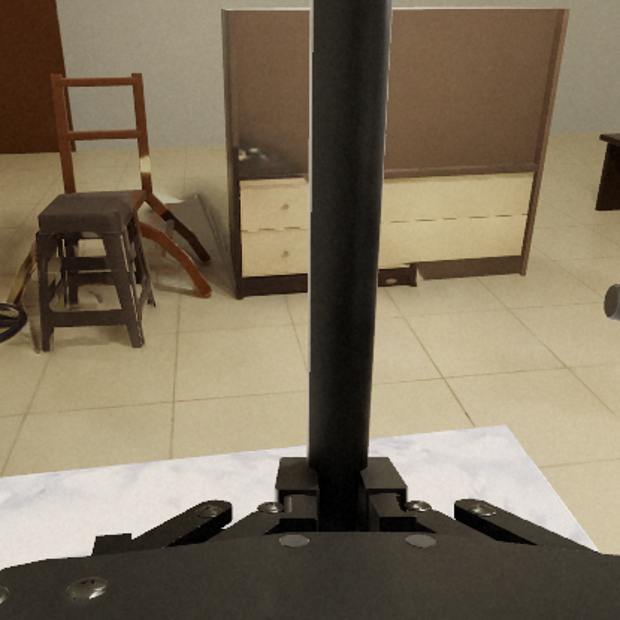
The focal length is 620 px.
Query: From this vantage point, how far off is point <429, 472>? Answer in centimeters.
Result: Its depth is about 51.5 cm.
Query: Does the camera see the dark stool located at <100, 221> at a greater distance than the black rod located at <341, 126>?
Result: Yep.
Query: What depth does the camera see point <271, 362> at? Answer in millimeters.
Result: Maybe 1997 mm.
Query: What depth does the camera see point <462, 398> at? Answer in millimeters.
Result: Depth: 1839 mm.
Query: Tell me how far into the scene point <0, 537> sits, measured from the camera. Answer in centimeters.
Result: Depth: 45.0 cm.
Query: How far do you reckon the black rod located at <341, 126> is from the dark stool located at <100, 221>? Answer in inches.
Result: About 76.2 in, straight-line.
